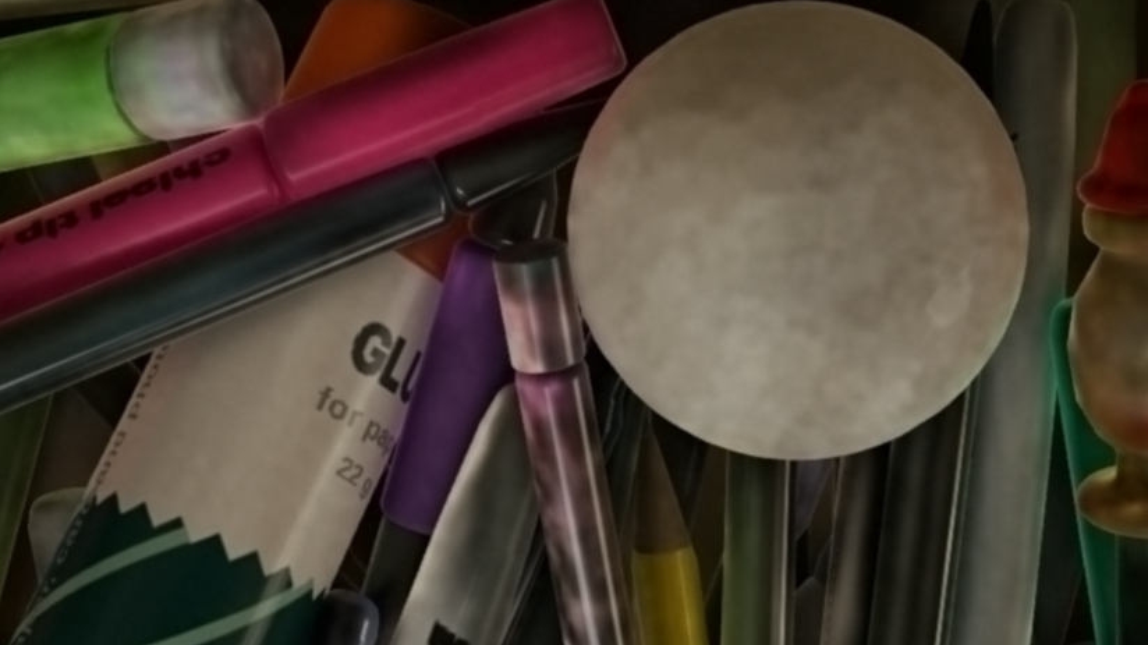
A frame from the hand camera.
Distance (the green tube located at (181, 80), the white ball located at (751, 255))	6 centimeters
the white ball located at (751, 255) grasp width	4 centimeters
